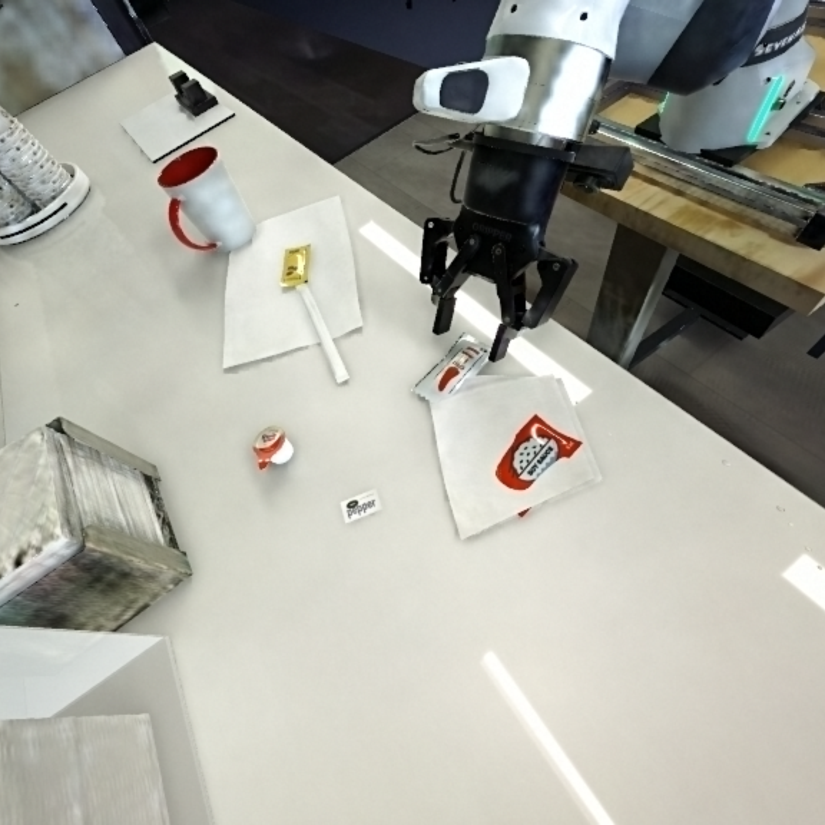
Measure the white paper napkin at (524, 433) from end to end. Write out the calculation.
Actual size ≈ 12.9 cm
Endpoints: (441, 468), (575, 413)
Size in pixels = √((575 - 441)² + (468 - 413)²) = 145 px
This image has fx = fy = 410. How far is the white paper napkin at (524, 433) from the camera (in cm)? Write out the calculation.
Depth = focal length · actual size / size in pixels = 410 · 12.9 / 145 = 36.5 cm
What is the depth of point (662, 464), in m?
0.331
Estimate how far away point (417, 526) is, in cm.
35.2
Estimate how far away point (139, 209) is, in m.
0.761
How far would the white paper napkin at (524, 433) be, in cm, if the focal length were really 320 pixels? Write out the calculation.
Depth = focal length · actual size / size in pixels = 320 · 12.9 / 145 = 28.5 cm
